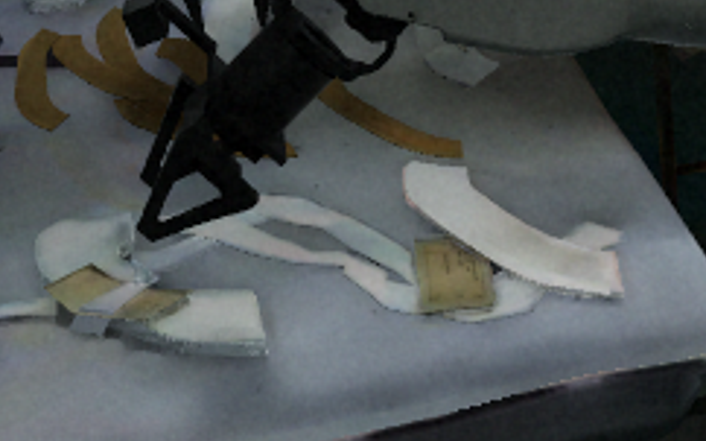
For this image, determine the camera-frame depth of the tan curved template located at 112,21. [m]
1.78 meters
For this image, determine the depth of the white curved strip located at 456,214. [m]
1.37 meters
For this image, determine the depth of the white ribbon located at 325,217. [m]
1.40 meters
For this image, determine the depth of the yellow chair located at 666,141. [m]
2.66 meters
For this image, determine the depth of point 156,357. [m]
1.26 meters
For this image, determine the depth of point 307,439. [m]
1.16 meters
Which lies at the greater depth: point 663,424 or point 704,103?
point 704,103
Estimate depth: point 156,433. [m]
1.19 meters
